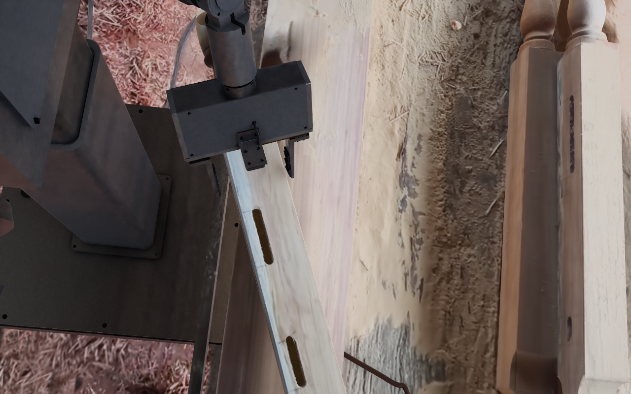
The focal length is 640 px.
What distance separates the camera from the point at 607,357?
880 mm

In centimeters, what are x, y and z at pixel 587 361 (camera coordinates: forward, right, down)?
(87.4, 36.9, 22.3)

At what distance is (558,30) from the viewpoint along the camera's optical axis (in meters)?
1.143

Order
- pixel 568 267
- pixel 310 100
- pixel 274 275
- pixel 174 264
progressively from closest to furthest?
pixel 310 100, pixel 274 275, pixel 568 267, pixel 174 264

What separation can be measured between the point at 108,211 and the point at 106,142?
0.205m

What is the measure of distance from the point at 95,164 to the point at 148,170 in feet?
1.251

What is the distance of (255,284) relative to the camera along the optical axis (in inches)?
36.64

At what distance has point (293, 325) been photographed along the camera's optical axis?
0.856 metres

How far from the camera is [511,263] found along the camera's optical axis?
100.8 cm

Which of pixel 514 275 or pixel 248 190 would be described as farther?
pixel 514 275

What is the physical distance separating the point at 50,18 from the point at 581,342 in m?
0.768

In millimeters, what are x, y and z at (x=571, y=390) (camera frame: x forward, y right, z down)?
(900, 357, 270)

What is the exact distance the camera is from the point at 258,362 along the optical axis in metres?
0.904

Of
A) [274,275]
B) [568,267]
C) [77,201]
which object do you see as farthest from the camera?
[77,201]

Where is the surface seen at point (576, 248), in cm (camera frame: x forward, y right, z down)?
(93.4, 37.8, 7.5)

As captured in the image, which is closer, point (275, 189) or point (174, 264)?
point (275, 189)

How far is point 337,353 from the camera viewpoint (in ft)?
3.016

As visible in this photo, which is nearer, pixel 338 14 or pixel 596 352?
pixel 596 352

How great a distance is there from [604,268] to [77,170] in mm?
740

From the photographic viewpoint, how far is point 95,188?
93.2cm

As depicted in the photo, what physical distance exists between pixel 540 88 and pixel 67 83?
2.402 feet

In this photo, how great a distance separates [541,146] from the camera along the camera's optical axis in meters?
1.033

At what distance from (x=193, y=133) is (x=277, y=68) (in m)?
0.126
